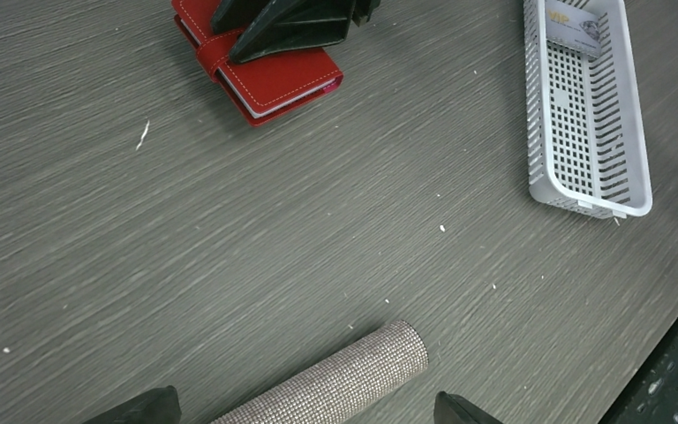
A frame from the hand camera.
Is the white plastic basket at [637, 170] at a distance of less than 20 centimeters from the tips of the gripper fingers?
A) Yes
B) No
B

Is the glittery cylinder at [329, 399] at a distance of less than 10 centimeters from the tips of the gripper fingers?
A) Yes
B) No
B

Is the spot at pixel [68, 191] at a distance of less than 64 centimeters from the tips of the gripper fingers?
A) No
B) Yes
B

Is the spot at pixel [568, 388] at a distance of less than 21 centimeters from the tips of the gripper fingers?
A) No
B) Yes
A

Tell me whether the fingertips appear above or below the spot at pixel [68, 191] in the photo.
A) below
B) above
A

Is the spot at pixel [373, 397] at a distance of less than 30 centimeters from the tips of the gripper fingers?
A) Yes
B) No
A

